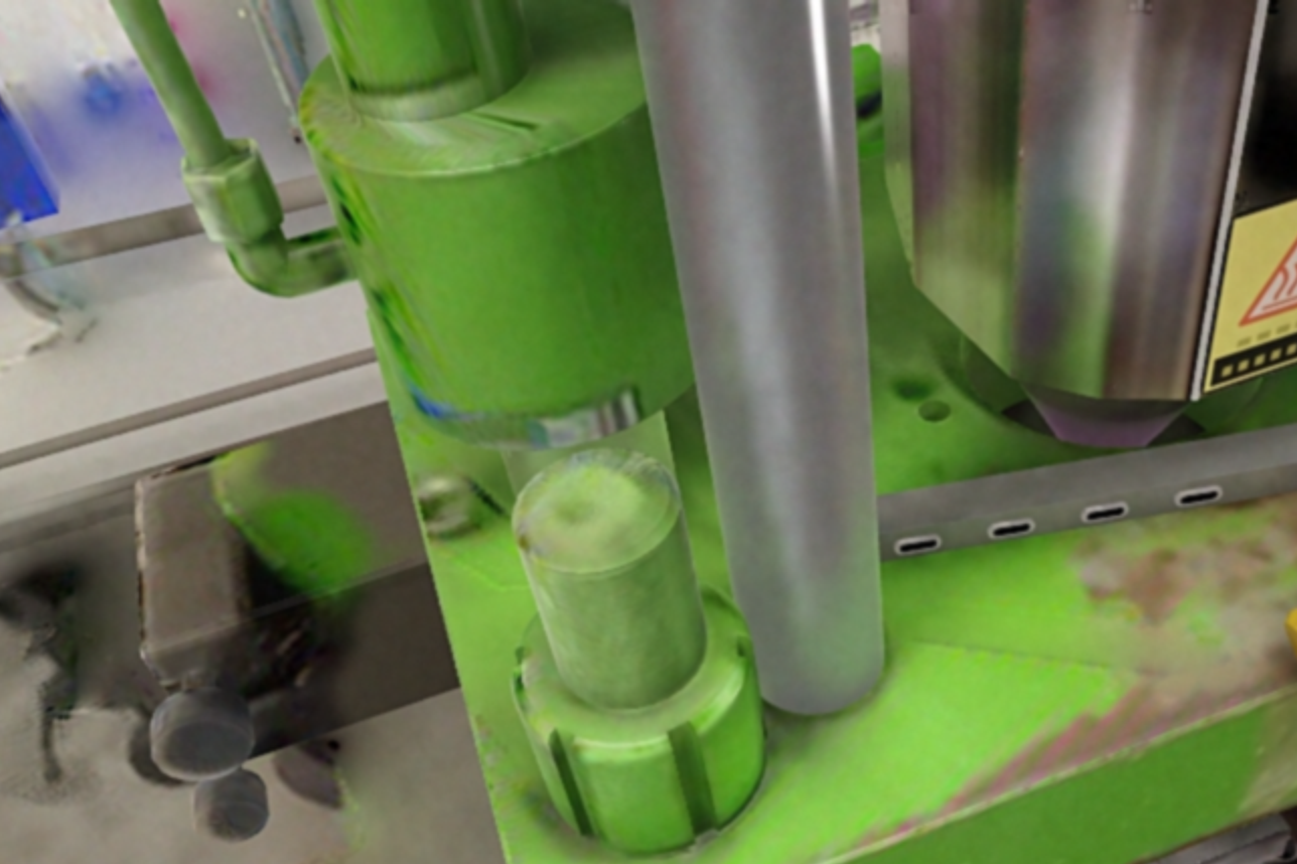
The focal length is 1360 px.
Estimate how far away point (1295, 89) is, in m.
0.29
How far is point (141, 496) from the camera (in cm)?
67.3
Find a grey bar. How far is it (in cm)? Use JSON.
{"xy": [1245, 468], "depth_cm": 36.9}
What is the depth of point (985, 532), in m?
0.37
